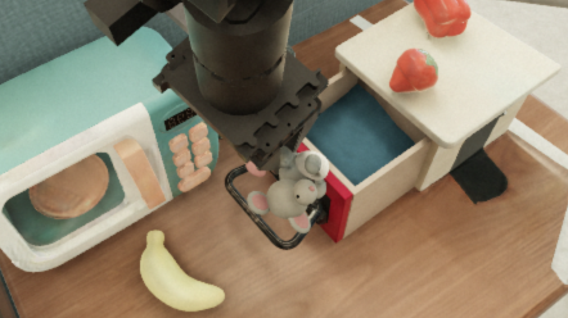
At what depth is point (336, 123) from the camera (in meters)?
0.541

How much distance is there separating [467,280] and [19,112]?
1.375ft

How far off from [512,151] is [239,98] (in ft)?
1.242

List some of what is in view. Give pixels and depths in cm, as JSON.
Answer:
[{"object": "red strawberry", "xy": [419, 75], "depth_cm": 46.4}, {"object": "grey plush mouse", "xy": [292, 181], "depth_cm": 41.3}, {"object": "drawer box", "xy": [492, 67], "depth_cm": 51.5}, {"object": "yellow banana", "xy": [161, 260], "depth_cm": 47.3}]

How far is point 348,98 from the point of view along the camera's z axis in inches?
21.67

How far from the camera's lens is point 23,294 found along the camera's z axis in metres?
0.481

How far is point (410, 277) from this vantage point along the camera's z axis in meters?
0.503

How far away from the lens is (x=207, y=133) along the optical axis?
1.593ft

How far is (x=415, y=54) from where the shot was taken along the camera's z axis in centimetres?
46.7

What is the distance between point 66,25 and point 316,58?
314mm

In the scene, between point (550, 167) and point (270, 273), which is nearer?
point (270, 273)

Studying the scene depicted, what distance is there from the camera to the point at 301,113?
1.170 ft

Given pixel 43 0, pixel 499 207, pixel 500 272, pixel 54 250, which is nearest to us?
pixel 43 0

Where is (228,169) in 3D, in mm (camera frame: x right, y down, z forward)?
(-60, 12, 565)

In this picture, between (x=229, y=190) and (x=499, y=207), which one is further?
(x=499, y=207)

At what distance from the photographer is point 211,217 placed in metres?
0.532

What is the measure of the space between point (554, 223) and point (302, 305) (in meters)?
0.260

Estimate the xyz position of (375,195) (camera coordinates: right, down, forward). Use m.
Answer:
(0.083, 0.033, 0.493)
